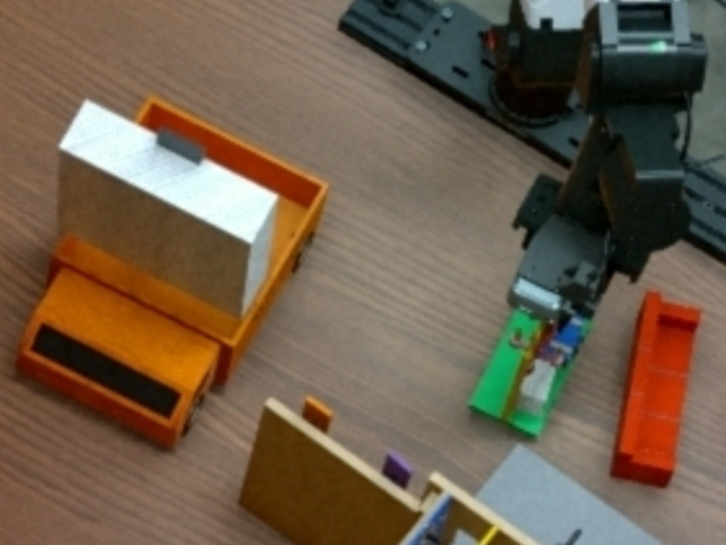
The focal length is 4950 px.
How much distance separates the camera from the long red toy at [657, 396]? 3.83 metres
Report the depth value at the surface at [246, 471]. 3.71 metres
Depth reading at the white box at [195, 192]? 3.55 metres
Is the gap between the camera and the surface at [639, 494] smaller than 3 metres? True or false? false
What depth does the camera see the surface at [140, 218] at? 3.61 metres
